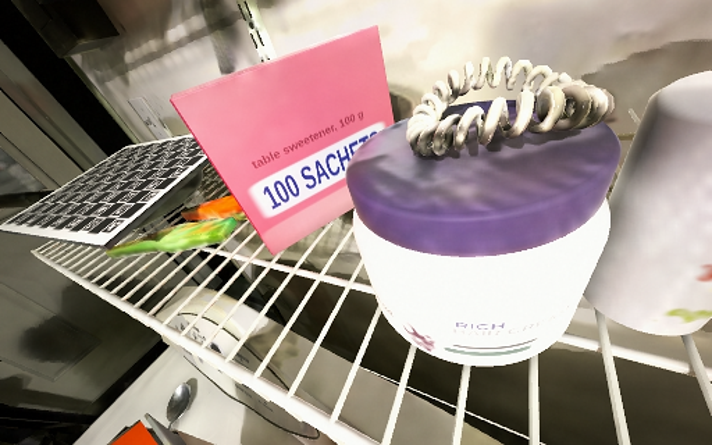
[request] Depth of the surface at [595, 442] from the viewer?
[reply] Its depth is about 731 mm.
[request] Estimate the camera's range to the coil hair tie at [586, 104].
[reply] I'd estimate 65 mm.
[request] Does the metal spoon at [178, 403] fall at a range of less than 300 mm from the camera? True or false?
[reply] False
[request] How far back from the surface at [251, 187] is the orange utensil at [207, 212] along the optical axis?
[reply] 110 mm.
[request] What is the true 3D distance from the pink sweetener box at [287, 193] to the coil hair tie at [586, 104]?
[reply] It's about 176 mm.
